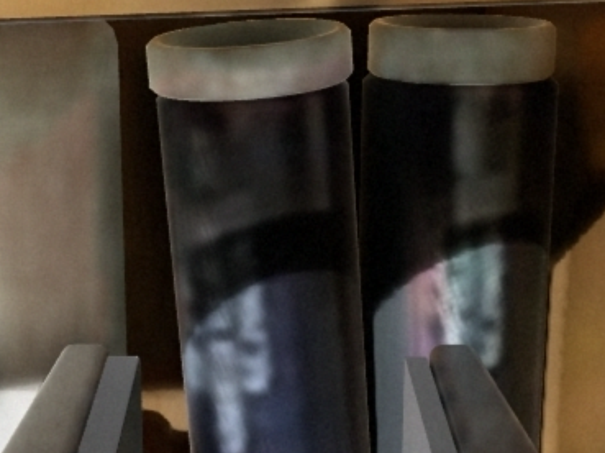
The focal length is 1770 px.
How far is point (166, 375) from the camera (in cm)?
18.4
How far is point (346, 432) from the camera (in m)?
0.17
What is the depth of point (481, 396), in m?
0.15
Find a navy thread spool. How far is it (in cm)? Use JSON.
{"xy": [271, 447], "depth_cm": 17.2}
